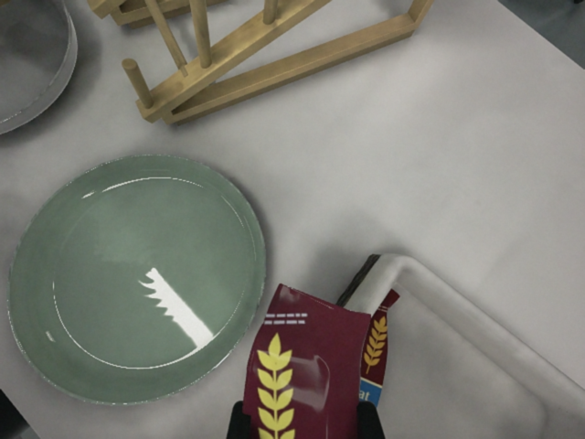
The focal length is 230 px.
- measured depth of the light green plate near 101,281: 18.1 centimetres.
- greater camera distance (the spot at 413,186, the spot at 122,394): The spot at 413,186.
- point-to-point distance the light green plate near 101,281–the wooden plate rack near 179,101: 15.6 centimetres.
